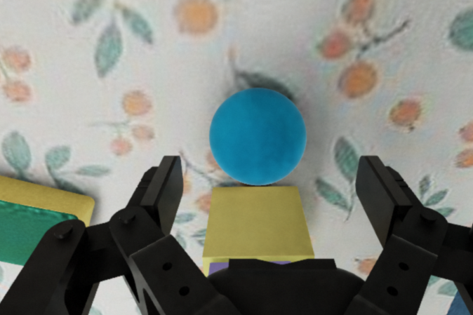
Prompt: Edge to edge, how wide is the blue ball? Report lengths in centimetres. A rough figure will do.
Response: 6

